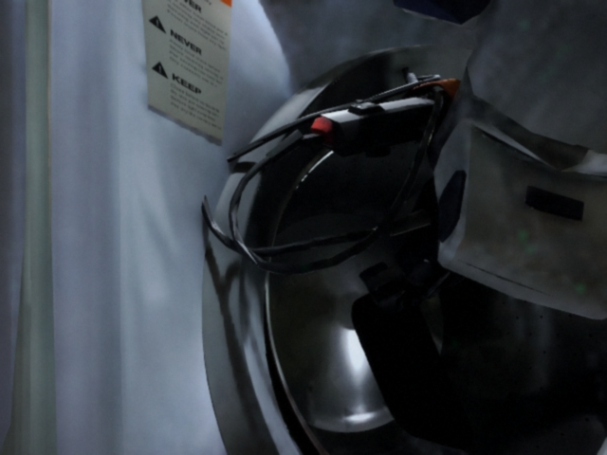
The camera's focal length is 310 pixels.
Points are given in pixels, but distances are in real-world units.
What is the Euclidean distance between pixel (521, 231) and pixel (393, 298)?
approx. 12.2 cm
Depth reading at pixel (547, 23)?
approx. 10.5 cm
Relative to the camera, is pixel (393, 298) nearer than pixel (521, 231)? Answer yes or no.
no
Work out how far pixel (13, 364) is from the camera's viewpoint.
approx. 10.4 cm
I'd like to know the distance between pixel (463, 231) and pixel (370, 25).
approx. 25.5 cm
